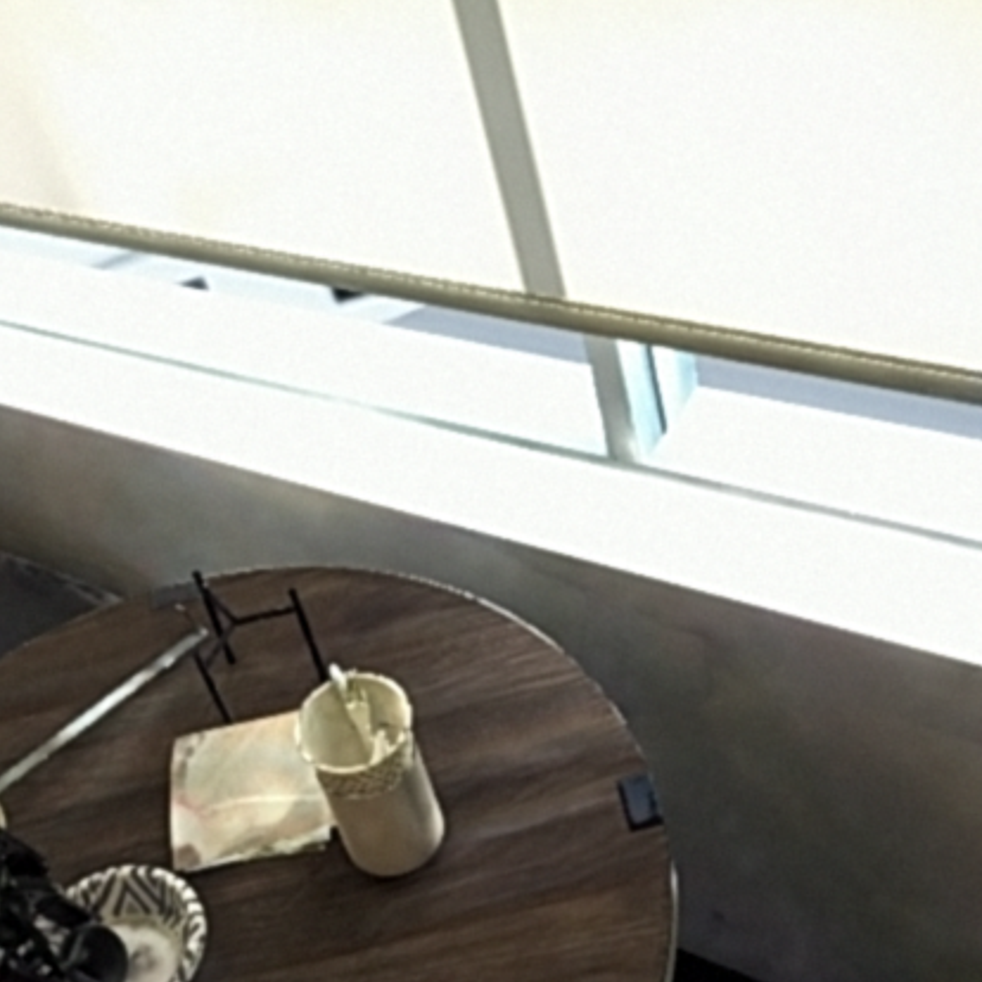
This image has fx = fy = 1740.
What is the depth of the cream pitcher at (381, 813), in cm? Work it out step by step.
Real size ≈ 7.8 cm
Opposite edges: (339, 831), (433, 793)
Apparent size = sqrt((433 - 339)^2 + (831 - 793)^2) = 101 px
Depth = focal length * real size / apparent size = 1740 * 7.8 / 101 = 134.4 cm
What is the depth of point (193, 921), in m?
1.31
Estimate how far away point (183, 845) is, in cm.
140.7
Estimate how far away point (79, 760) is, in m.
1.53
